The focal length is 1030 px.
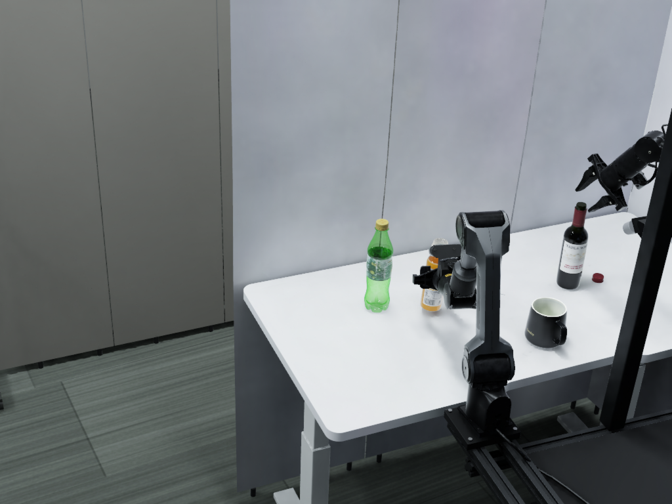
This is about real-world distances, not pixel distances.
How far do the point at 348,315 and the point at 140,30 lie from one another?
1140 millimetres

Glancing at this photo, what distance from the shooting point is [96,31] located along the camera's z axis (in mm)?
2994

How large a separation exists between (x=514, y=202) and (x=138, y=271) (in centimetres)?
131.8

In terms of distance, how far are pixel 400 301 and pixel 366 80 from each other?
555 millimetres

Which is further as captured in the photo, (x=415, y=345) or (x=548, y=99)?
(x=548, y=99)

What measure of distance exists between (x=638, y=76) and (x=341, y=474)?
4.711ft

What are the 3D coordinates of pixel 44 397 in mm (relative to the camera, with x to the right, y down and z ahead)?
(-950, 475, 3366)

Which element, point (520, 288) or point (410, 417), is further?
point (520, 288)

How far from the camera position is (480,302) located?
2.049m

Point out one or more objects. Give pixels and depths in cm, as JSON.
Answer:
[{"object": "wine bottle", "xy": [575, 265], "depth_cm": 261.5}, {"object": "mug", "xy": [548, 322], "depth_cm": 239.5}, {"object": "green soda bottle", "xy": [377, 289], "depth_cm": 249.8}]

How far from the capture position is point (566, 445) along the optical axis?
7.094 feet

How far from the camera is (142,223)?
11.061 ft

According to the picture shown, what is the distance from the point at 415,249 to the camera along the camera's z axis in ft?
9.166

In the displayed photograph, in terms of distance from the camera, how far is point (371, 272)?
8.127 ft

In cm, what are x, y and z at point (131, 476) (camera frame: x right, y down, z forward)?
(-60.9, 66.8, 307.2)

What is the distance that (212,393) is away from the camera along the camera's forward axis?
3414mm

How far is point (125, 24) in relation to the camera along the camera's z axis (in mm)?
3018

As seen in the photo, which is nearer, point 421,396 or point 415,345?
point 421,396
